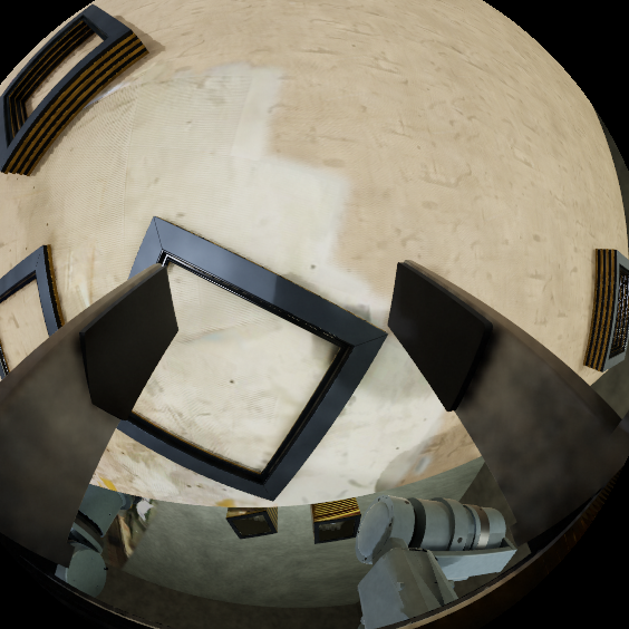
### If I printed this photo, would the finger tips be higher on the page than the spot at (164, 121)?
No.

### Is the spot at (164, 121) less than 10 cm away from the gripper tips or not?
No.

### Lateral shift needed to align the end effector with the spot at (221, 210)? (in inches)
Left 2 in.

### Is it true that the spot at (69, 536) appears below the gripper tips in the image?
Yes.

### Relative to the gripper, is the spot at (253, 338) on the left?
Yes.

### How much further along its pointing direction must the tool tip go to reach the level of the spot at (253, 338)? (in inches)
3 in.

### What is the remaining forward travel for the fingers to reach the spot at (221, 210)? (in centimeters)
11 cm.

